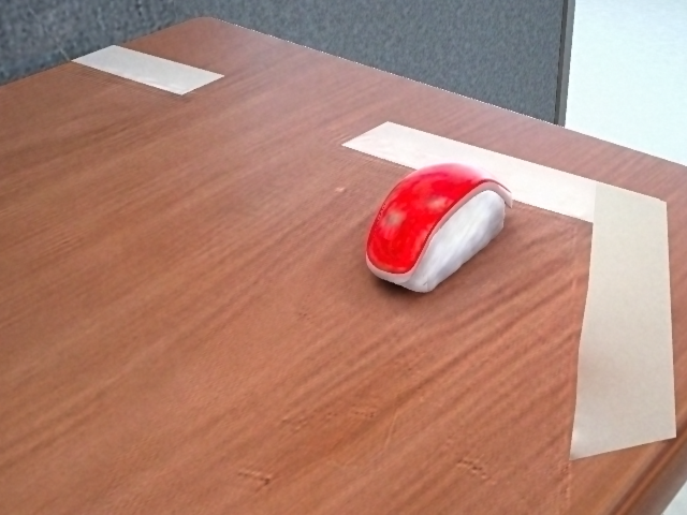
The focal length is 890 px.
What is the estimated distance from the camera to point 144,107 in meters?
0.45

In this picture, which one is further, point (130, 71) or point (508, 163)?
point (130, 71)

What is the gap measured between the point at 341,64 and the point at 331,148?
9.7 cm

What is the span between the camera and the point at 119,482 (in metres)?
0.24

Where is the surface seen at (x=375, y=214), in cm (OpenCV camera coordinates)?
(1.3, -1.7, 35.1)

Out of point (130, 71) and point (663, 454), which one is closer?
point (663, 454)

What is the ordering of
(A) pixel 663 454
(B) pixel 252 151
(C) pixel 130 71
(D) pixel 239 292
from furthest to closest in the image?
(C) pixel 130 71 → (B) pixel 252 151 → (D) pixel 239 292 → (A) pixel 663 454

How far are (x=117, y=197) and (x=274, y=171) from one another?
6.7 cm

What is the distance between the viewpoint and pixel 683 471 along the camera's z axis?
0.817ft

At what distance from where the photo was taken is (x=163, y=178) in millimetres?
386

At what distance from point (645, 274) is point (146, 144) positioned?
0.23 m

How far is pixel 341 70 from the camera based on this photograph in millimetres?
473

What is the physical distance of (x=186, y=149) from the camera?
1.336 feet

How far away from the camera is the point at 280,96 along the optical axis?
1.477ft

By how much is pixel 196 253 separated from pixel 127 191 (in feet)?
0.20

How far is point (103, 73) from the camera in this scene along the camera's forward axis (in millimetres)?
490

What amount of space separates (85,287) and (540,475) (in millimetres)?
176

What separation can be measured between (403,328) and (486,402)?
43 mm

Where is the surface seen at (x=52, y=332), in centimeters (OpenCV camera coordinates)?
(-9.9, 2.5, 30.1)

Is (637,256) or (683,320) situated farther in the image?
(637,256)

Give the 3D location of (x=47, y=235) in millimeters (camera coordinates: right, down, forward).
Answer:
(-117, -9, 353)

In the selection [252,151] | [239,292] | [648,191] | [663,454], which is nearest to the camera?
[663,454]

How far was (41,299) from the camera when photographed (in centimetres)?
31.7
